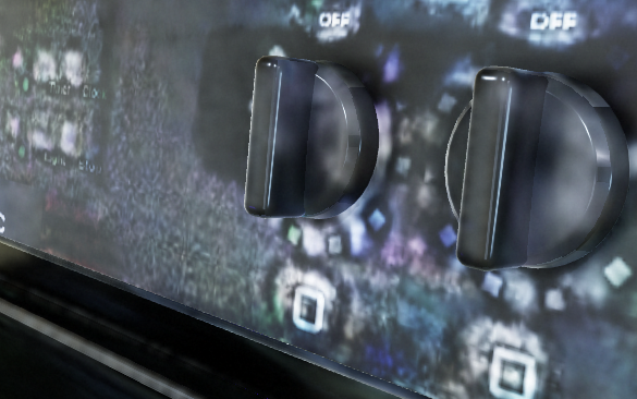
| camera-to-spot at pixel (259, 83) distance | 25 cm |
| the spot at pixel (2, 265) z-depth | 53 cm |
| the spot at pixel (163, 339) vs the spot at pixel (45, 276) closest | the spot at pixel (163, 339) |
